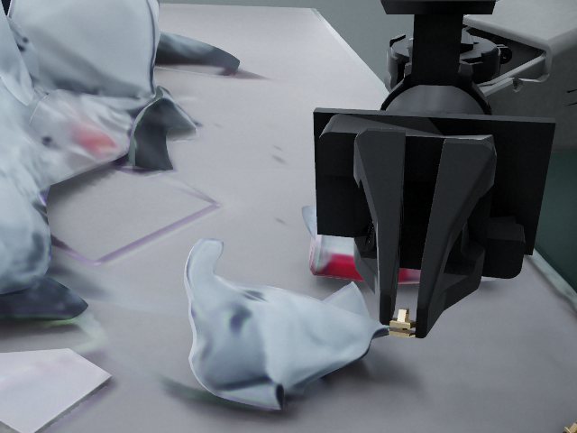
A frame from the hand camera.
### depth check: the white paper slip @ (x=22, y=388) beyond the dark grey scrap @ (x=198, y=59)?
Nope

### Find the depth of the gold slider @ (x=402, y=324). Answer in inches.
About 7.7 in

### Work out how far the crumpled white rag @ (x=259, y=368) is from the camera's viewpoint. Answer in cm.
About 28.7 cm

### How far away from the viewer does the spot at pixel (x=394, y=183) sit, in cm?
About 22.4 cm

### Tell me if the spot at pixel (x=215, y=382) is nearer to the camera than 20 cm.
Nope

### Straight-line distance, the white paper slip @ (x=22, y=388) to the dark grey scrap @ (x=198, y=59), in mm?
About 897 mm

